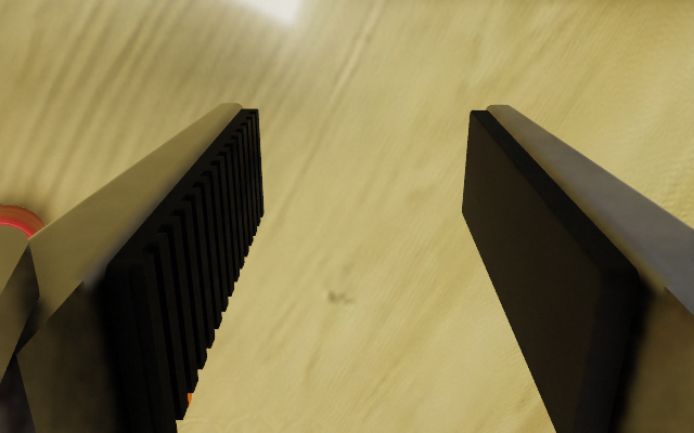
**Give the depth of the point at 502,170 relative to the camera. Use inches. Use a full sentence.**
Measured from the camera, the point at 502,170 is 3.2 inches away.

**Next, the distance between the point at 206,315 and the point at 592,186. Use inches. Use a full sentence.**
In the real scene, the point at 206,315 and the point at 592,186 are separated by 1.8 inches, point to point.

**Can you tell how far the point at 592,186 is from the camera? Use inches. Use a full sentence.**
The camera is separated from the point at 592,186 by 2.5 inches.

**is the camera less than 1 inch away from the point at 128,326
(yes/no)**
No.

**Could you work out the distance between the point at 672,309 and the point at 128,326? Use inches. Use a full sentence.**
As the crow flies, the point at 672,309 to the point at 128,326 is 1.7 inches.

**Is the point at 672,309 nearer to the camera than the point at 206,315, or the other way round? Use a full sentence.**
In the comparison between the point at 206,315 and the point at 672,309, the closer to the camera is the point at 672,309.

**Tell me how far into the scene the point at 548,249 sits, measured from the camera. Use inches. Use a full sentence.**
Seen from the camera, the point at 548,249 lies at a depth of 2.4 inches.

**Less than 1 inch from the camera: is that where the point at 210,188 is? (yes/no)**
No.

